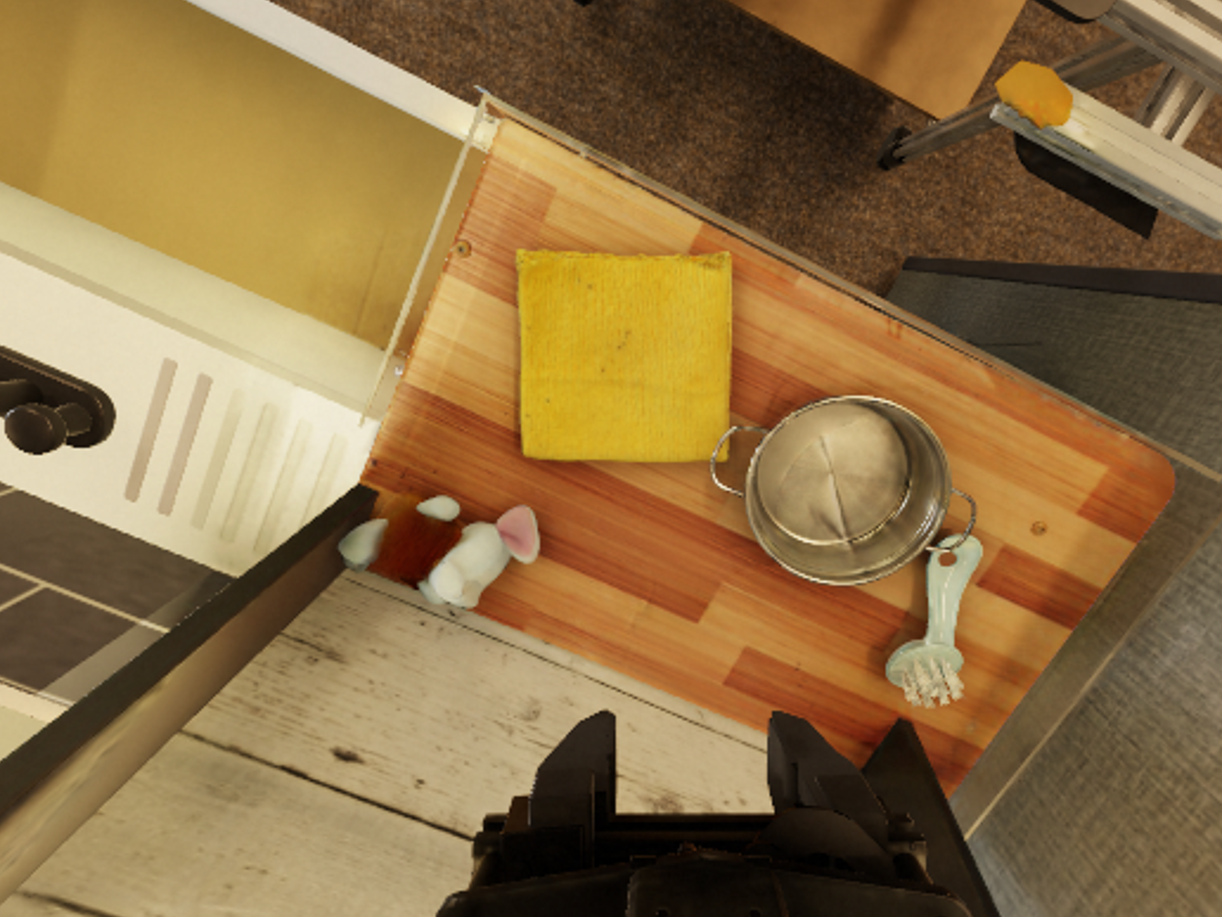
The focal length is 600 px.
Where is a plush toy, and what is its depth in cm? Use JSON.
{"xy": [455, 572], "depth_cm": 29.1}
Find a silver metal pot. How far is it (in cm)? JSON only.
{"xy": [870, 489], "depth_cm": 31.4}
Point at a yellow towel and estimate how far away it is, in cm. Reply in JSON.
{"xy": [583, 370], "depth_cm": 28.8}
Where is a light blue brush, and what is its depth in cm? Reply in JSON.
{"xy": [917, 664], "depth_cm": 31.6}
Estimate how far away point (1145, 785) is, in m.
0.303
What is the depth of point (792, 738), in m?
0.164
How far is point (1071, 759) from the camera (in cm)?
34.1
